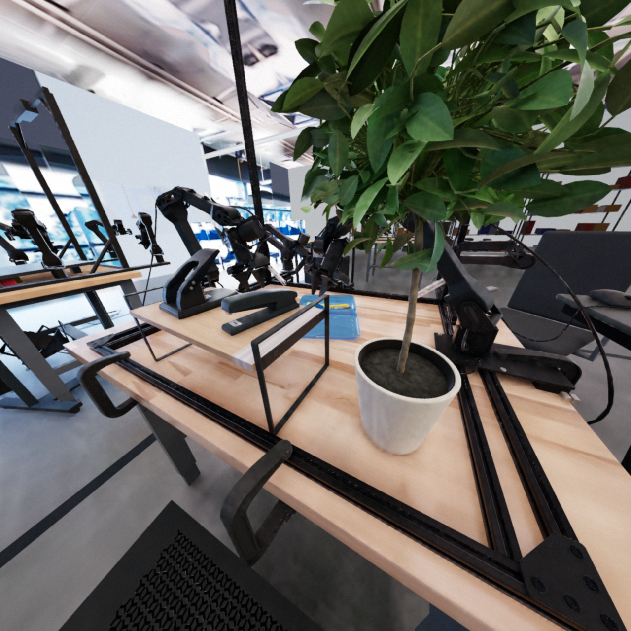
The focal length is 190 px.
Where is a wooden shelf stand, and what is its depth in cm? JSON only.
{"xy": [284, 329], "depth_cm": 32.8}
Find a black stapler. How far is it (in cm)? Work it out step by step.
Pixel: (244, 301)
Edge pixels: (251, 291), (264, 322)
Span in the image = sqrt((264 - 251)^2 + (322 - 291)^2) = 34 px
Actual span ≈ 6.0 cm
Distance from the camera = focal length * actual span / span in the image = 190 * 6.0 / 34 = 33.5 cm
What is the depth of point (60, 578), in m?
0.697
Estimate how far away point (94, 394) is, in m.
0.433
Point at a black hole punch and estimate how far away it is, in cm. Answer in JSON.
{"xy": [192, 293], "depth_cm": 38.7}
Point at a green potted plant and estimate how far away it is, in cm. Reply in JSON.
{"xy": [522, 45], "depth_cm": 9.6}
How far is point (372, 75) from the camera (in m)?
0.127
